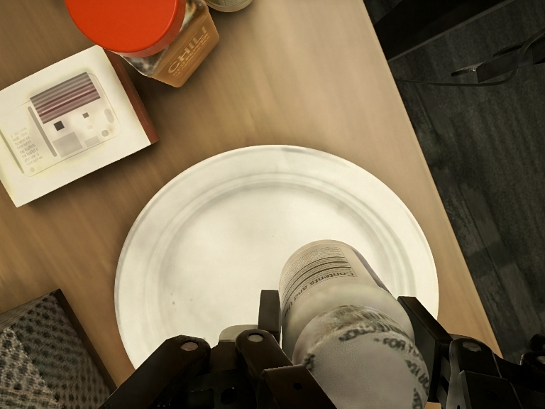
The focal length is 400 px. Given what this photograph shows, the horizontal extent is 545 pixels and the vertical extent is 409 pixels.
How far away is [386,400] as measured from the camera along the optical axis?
4.61 inches

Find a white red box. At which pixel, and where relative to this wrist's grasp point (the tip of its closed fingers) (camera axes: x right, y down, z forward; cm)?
(52, 146), offset (-15.6, -7.9, 7.3)

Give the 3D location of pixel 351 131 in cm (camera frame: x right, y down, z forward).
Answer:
(5.3, -4.9, 27.1)

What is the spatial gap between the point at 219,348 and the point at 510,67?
447mm

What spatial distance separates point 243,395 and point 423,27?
80.7cm

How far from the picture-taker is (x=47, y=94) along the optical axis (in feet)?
0.768

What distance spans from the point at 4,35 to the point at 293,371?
27.6 cm

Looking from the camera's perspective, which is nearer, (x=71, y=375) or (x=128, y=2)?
(x=128, y=2)

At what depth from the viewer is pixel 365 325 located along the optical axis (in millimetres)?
114

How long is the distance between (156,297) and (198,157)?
0.333 ft

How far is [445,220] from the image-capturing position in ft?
0.937

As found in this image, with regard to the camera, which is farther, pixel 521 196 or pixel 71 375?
pixel 521 196

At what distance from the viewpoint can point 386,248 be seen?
277 millimetres

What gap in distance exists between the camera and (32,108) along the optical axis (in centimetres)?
23.5

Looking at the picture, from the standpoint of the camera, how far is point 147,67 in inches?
7.07

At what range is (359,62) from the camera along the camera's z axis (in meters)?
0.262

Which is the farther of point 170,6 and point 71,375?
point 71,375

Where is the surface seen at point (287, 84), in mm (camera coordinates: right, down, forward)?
(10, -78, 264)
